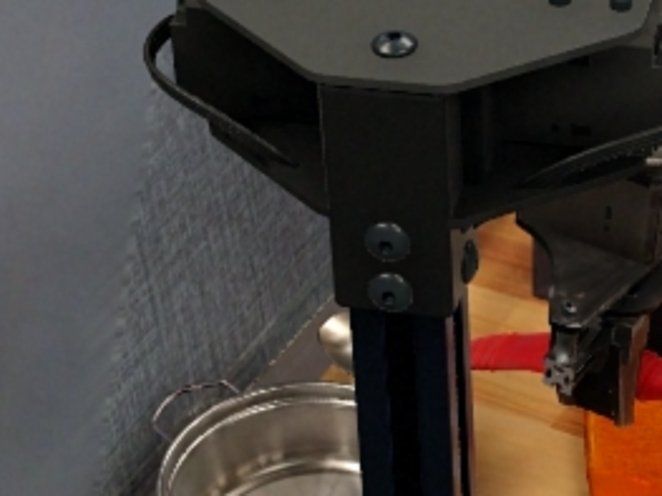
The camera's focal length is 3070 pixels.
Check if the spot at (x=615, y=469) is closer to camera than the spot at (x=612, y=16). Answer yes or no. no
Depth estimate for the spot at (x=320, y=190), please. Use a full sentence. The photo places the spot at (x=320, y=190) at a depth of 60.8 cm.
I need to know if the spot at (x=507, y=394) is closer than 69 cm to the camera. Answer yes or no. no
